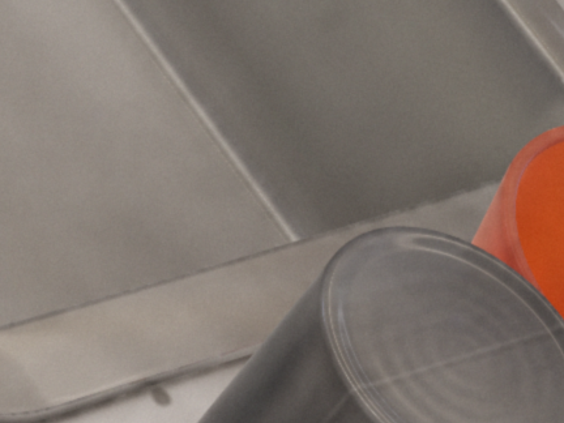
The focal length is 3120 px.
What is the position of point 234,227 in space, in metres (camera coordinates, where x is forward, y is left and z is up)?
(0.601, 0.009, -0.003)

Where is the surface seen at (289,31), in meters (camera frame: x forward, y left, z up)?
(0.602, -0.001, 0.035)

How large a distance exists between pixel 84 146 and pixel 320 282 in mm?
195

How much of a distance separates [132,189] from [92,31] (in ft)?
0.13

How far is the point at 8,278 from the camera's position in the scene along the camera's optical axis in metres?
0.56

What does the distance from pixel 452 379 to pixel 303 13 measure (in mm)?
203

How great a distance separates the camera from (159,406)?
1.536 ft

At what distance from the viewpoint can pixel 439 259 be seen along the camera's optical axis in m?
0.42

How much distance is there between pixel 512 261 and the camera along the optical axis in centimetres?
46.2

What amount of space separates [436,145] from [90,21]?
3.16 inches

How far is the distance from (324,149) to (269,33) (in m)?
0.03

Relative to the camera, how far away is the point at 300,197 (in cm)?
60.6

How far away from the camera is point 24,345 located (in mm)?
458

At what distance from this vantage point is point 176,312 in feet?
1.57

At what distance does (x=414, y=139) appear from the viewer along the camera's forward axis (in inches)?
23.09

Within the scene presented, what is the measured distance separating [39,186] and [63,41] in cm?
4.1

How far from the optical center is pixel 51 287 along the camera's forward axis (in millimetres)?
568

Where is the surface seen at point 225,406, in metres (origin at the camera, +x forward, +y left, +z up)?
(0.422, 0.008, -0.026)
